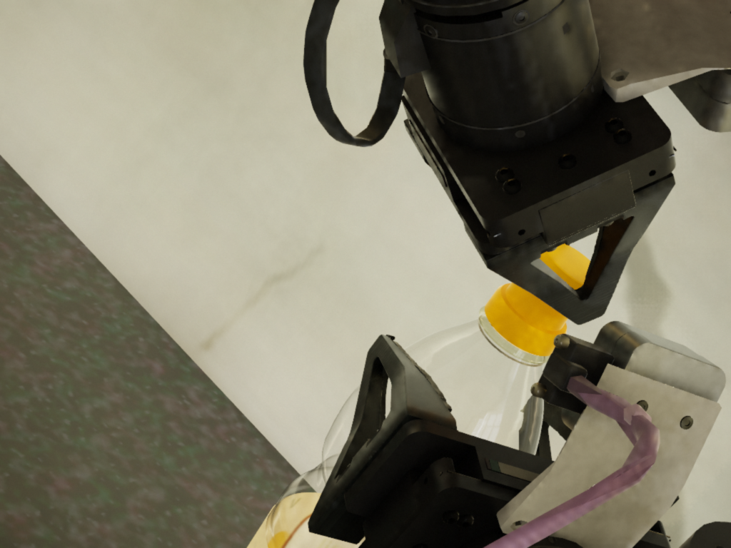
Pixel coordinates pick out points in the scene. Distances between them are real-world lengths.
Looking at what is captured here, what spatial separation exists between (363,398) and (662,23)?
0.182 m

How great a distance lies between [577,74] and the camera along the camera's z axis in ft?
1.587

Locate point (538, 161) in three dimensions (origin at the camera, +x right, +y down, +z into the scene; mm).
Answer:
(54, -35, 489)

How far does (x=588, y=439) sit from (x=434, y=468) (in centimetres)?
5.2

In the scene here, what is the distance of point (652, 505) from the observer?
532 millimetres

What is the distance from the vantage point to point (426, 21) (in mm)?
465

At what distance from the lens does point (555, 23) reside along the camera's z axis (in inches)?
18.31

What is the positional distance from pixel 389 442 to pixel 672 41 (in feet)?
0.538

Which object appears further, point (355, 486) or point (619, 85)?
point (355, 486)

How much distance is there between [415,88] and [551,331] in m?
0.113

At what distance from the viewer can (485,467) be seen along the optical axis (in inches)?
20.74

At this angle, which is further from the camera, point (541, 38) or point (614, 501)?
point (614, 501)

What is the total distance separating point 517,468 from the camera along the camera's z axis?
21.10 inches

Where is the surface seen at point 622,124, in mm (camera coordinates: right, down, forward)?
(81, -47, 488)

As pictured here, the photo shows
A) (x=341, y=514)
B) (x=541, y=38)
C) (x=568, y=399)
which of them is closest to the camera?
(x=541, y=38)

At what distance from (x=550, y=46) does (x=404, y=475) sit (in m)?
0.160

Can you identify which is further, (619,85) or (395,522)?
(395,522)

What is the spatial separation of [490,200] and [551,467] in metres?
0.094

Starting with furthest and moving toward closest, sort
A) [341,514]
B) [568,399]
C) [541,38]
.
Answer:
[341,514] → [568,399] → [541,38]

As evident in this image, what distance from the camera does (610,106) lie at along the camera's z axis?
1.629ft

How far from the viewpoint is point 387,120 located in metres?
0.510

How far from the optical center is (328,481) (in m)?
0.573

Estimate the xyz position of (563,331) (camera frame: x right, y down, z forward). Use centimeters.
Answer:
(7.5, 2.2, 58.7)
